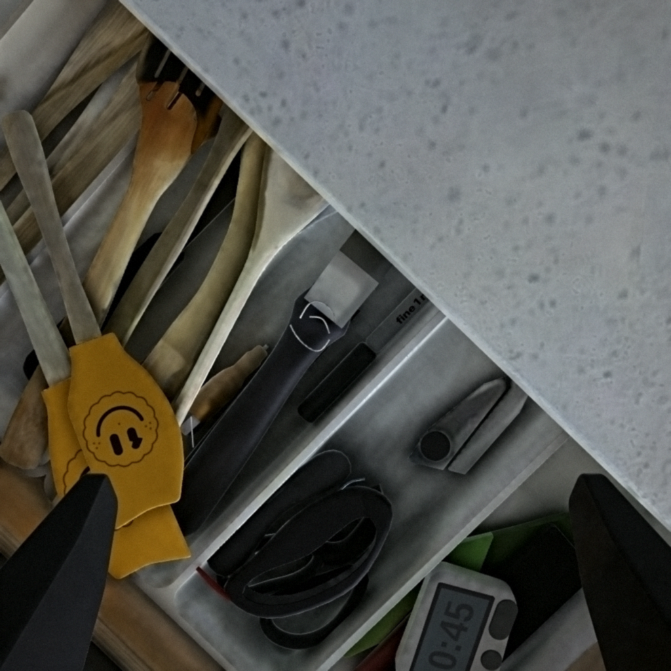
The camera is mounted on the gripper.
> Depth reading at the wooden spatula at x=160, y=128, in mm?
342 mm
> What's the depth of the small yellow spatula at x=130, y=438 in this frame, in mm?
332 mm
> What's the distance from my viewpoint to the black-handled utensil at x=354, y=267, in mm?
339 mm
> Check: the pale wooden spoon at x=280, y=185 nearer than 500 mm to camera?
Yep
> What's nearer the camera in this picture, pixel x=565, y=99 or pixel x=78, y=266?
Pixel x=565, y=99
> Tell me which of pixel x=460, y=116 and pixel x=482, y=407 sits nearer to the lens.
Pixel x=460, y=116
> Give me the depth of pixel x=596, y=368. In mm, please.
230 mm
